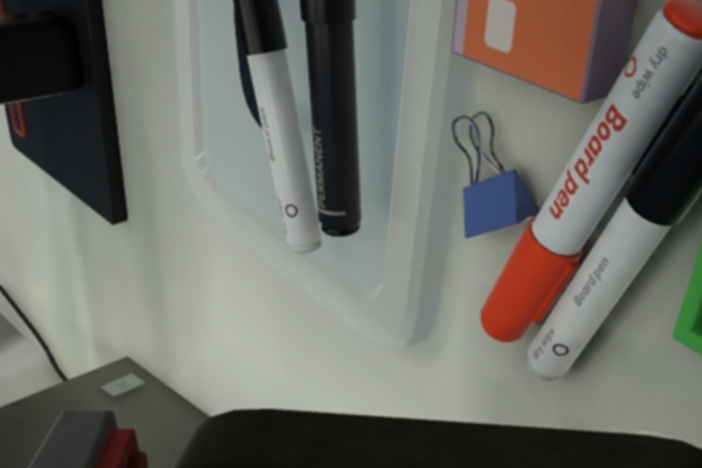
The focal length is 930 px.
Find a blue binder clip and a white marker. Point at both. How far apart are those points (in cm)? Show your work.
Blue binder clip: pixel (496, 194), depth ≈ 32.5 cm
White marker: pixel (272, 84), depth ≈ 37.5 cm
Difference in the image plane ≈ 9.9 cm
Depth difference = 37.5 − 32.5 = 5.0 cm
Straight-line distance = √(difference in the image plane² + depth difference²) = √(9.9² + 5.0²) = 11.1 cm
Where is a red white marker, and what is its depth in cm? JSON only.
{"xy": [576, 200], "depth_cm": 28.5}
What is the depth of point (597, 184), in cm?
27.8
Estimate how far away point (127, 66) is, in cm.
53.7
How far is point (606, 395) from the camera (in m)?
0.329
